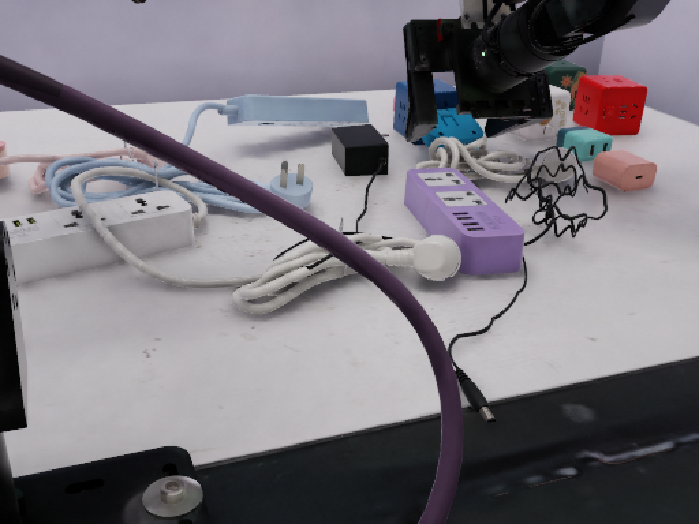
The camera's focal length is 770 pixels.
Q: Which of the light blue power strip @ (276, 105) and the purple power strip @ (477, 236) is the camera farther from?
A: the light blue power strip
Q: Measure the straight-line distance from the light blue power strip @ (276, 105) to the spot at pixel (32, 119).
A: 31.4 centimeters
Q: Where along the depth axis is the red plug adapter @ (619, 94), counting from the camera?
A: 90.1 centimeters
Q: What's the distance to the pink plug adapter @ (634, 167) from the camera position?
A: 73.8 centimeters
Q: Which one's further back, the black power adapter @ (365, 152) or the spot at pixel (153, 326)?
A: the black power adapter @ (365, 152)
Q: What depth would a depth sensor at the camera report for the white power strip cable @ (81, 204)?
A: 55.5 centimeters
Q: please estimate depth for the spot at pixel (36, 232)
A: 53.8 centimeters
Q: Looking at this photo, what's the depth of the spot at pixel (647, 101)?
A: 117.3 centimeters
